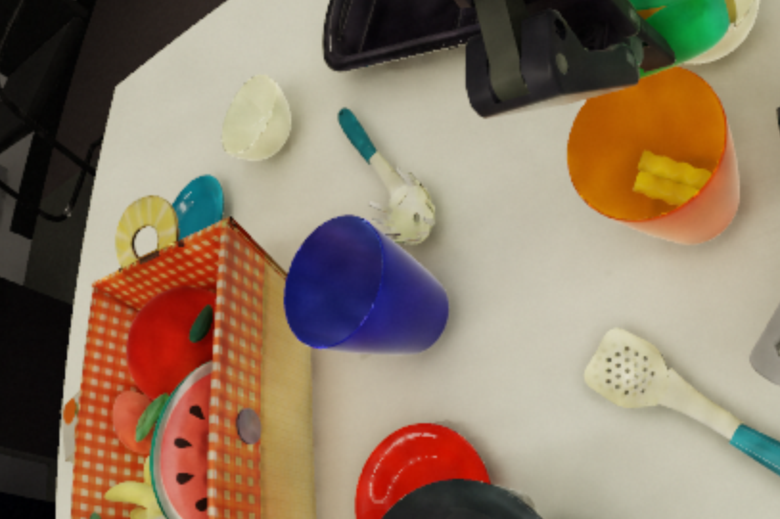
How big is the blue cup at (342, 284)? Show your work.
Physical size ≈ 9.2 cm
Opposite edges: (286, 284), (440, 284)
Apparent size = 440 - 286 = 154 px
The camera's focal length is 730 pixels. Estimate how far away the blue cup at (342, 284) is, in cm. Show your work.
Depth = focal length × physical size / apparent size = 730 × 9.2 / 154 = 43.6 cm
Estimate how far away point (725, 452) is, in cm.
31.7
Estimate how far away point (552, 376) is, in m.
0.384
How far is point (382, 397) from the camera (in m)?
0.440
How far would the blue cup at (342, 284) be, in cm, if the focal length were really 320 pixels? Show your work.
Depth = focal length × physical size / apparent size = 320 × 9.2 / 154 = 19.1 cm
